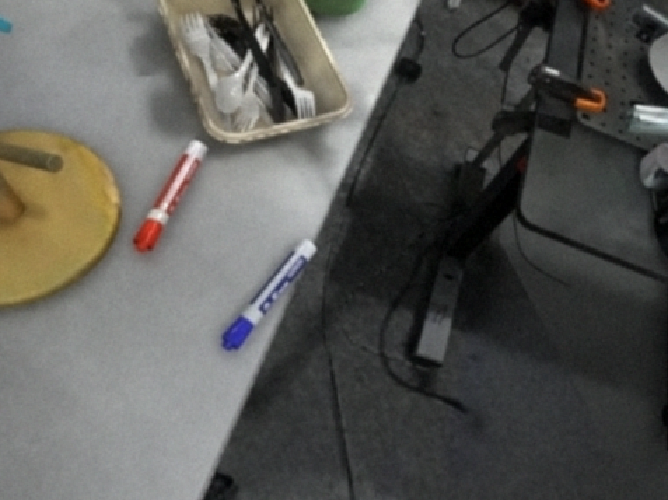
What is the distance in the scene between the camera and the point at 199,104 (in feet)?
1.69

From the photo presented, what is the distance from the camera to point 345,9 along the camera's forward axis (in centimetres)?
64.5

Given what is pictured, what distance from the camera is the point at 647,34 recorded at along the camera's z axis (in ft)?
2.33

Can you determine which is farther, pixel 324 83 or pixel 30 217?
pixel 324 83

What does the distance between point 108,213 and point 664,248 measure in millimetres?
593

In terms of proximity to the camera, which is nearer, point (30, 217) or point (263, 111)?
point (30, 217)

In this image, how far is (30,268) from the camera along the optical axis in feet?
1.54

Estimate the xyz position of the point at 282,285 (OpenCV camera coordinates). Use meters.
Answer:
(-0.044, 0.030, 0.494)

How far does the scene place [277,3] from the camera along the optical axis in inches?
24.45

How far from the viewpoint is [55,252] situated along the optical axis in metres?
0.48

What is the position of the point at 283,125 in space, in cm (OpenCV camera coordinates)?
(-4.7, -12.3, 51.8)

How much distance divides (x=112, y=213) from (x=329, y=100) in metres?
0.24

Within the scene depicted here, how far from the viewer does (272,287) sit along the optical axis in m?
0.49

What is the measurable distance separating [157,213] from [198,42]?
0.20 meters

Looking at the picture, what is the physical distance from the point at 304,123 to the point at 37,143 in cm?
24.0

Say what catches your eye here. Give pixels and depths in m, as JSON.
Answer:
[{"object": "white plastic fork", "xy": [195, 38], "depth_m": 0.564}, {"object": "red marker", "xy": [165, 206], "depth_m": 0.505}, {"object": "wooden mug rack", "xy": [39, 231], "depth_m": 0.483}]

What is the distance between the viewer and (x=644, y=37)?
2.343 ft
